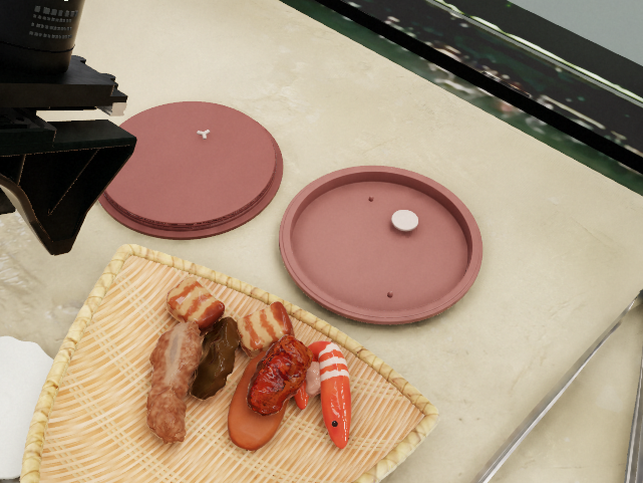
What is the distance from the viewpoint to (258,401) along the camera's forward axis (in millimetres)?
430

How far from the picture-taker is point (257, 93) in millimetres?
650

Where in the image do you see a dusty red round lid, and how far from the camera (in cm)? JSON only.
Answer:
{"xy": [172, 165], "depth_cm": 57.4}

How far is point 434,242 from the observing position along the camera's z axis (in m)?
0.55

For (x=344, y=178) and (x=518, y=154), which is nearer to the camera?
(x=344, y=178)

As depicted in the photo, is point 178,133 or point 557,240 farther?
point 178,133

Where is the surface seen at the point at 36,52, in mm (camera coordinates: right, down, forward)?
(-115, -76, 314)

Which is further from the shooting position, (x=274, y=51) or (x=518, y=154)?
(x=274, y=51)

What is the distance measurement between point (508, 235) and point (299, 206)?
0.15 metres

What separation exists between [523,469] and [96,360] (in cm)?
25.7

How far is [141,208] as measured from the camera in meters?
0.55

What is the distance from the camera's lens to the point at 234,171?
57.2 centimetres

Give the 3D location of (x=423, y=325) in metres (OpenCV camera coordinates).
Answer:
(0.068, 0.056, 0.503)

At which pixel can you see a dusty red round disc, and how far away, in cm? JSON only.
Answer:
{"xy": [410, 241], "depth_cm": 54.7}

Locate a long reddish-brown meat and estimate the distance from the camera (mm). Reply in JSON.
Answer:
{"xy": [181, 360], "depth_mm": 442}

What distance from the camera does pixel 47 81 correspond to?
0.32 m

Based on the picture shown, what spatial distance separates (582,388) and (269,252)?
22.8 centimetres

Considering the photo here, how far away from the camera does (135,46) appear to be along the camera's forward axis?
68.5 cm

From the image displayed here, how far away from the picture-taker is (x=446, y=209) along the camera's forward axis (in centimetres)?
56.8

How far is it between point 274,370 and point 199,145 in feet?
0.73
